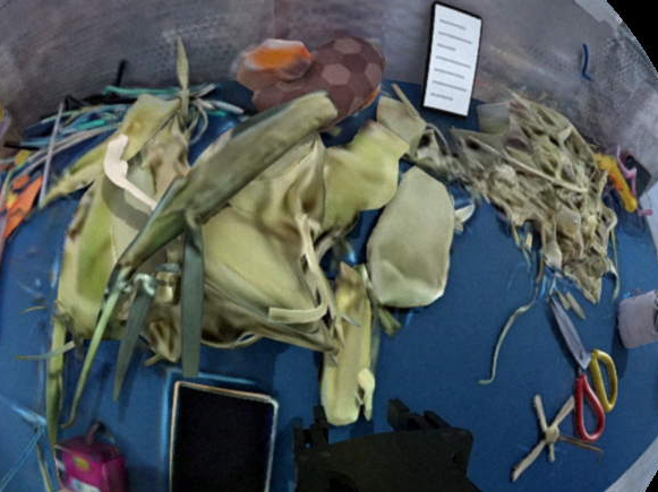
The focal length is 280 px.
You're trying to reach the black phone seen at (x=215, y=420). Move left or right?
=> Left, as far as I can tell.
How far away from the fingertips is the broad pale husk seen at (x=401, y=265)? Round it.
=> I estimate 12 centimetres.
The spot at (x=427, y=225) right of the gripper?
=> yes
Would the hand remain short of the long yellow husk seen at (x=356, y=301) following a 2 centimetres forward move along its axis?
=> yes
How far across, left or right, is the long green rolled husk seen at (x=299, y=115) from the jaws? Round it.
=> Should be 4 centimetres to the left.
TCP to the spot at (x=412, y=147), side/vertical/depth components? Round it.
=> 8 centimetres to the right, 23 centimetres up and 7 centimetres forward from the fingertips.
How far is it from the fingertips to the spot at (x=292, y=188)? Round it.
=> Close to 17 centimetres.
How far forward is the spot at (x=427, y=225), measured from the fingertips along where the gripper points? Round it.
=> Approx. 4 centimetres.
